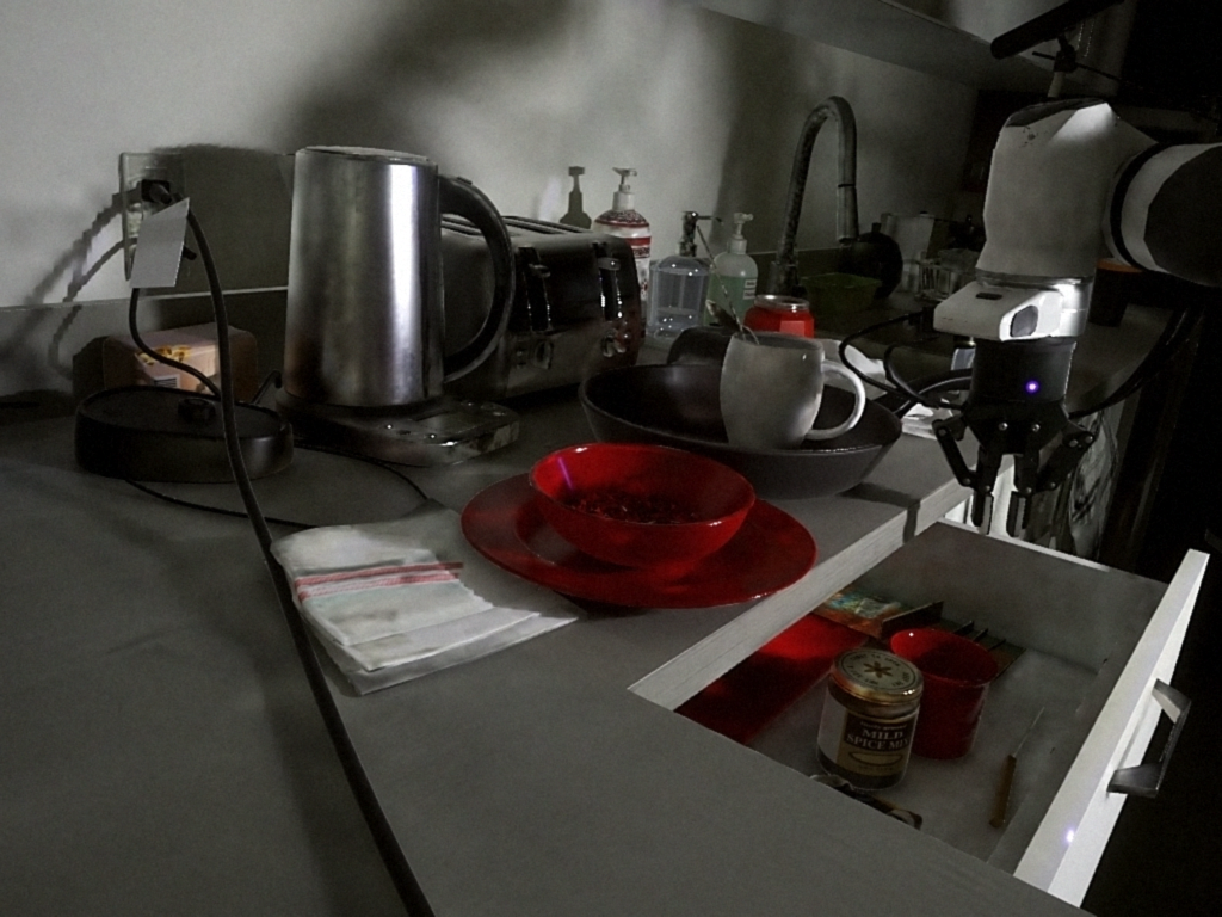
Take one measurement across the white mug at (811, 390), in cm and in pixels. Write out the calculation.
True span ≈ 13.7 cm
Endpoints: (719, 390), (863, 390)
Span in pixels = 863 - 719 = 144 px
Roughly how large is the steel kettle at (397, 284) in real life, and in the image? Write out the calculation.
True span ≈ 23.3 cm
Endpoints: (392, 150), (402, 406)
Span in pixels = sqrt((402 - 392)^2 + (406 - 150)^2) = 256 px
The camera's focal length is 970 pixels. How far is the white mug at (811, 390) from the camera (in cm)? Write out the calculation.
Depth = focal length * true span / span in pixels = 970 * 13.7 / 144 = 92.3 cm
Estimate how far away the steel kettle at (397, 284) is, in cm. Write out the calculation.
Depth = focal length * true span / span in pixels = 970 * 23.3 / 256 = 88.3 cm
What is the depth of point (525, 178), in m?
1.341
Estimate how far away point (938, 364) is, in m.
1.597
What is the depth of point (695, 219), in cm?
144.6
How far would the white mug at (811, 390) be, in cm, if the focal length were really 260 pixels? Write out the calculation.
Depth = focal length * true span / span in pixels = 260 * 13.7 / 144 = 24.7 cm
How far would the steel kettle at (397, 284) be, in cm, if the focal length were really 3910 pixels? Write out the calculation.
Depth = focal length * true span / span in pixels = 3910 * 23.3 / 256 = 355.9 cm
